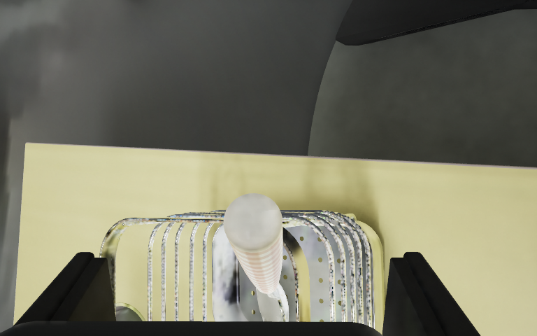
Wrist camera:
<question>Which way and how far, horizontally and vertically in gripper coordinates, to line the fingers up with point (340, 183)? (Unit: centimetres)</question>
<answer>The gripper should go 4.5cm to the right and 3.2cm down.</answer>
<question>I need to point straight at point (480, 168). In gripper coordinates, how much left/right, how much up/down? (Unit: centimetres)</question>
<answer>It's 10.6cm to the right and 1.1cm down.</answer>
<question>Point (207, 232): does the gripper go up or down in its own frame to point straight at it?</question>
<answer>For pointing at point (207, 232), the required vertical shift in the end effector's frame is down.</answer>
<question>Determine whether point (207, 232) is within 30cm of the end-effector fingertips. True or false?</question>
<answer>True.</answer>
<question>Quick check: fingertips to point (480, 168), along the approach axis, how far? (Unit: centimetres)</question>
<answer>I'd say 11.5cm.</answer>
